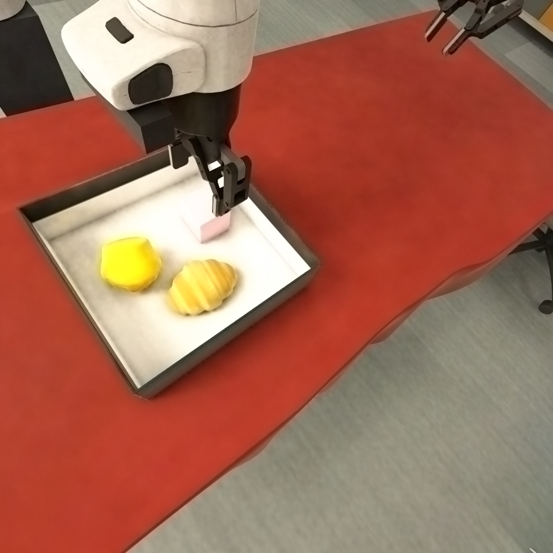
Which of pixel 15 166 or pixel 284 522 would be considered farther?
pixel 284 522

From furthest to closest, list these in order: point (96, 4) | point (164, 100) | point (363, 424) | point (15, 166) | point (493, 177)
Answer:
point (363, 424), point (493, 177), point (15, 166), point (164, 100), point (96, 4)

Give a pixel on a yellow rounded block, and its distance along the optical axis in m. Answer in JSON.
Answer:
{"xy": [135, 274], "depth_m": 0.366}

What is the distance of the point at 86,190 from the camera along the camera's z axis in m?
0.395

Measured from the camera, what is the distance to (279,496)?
99.7 centimetres

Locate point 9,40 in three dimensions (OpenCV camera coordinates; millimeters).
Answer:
(-491, -434, 589)

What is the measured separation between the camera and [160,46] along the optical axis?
202 mm

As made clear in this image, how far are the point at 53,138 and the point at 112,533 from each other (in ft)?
1.711

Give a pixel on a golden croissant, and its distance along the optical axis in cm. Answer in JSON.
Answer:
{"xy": [193, 290], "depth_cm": 38.8}

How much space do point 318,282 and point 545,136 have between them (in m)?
0.692

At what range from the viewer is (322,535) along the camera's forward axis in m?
0.977

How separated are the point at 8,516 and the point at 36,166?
0.426m

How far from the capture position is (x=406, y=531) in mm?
1023

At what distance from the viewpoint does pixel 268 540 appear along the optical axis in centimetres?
94.8

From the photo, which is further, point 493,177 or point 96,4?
point 493,177

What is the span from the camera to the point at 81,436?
1.119 feet

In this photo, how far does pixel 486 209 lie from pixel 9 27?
3.051ft

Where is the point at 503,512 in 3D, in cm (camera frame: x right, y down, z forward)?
(77.9, 81.1, 110.0)

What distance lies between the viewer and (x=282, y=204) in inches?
20.24
